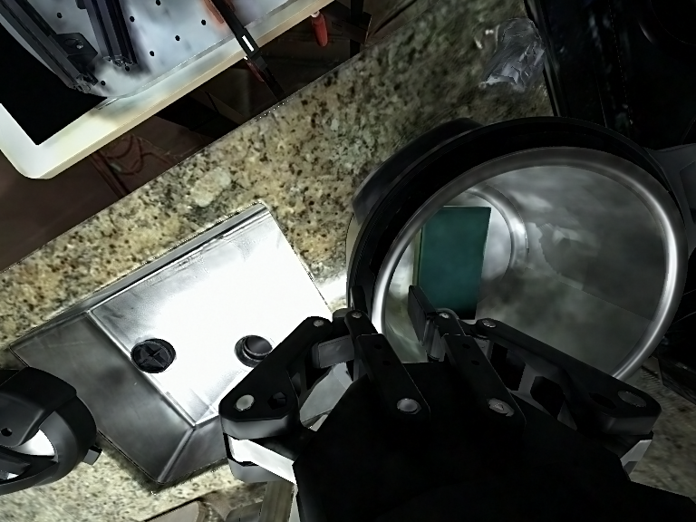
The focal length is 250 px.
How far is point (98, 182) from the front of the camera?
0.98 metres

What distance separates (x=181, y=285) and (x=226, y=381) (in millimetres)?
265

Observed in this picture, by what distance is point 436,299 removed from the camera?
0.28 m

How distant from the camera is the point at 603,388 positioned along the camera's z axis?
83 mm

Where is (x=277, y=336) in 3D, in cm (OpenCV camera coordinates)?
(-16.5, 17.8, 58.4)

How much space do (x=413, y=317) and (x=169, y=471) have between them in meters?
0.73

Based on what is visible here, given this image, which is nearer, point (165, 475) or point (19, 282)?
point (19, 282)

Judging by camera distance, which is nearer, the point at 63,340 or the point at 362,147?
the point at 362,147

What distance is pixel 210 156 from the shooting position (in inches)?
12.76

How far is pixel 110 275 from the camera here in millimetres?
368

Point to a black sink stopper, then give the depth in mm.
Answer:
(153,349), 569 mm

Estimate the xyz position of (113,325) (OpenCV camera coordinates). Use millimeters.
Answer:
(-528, 146, 560)

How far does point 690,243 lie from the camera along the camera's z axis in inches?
6.64

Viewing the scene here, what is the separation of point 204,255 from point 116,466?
0.43 meters

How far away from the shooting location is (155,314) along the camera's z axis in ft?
1.82

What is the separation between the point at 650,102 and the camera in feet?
0.88

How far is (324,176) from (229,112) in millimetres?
511

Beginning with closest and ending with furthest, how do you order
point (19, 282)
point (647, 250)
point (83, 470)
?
point (647, 250)
point (19, 282)
point (83, 470)

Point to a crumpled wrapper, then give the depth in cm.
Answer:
(513, 51), 28.2 cm
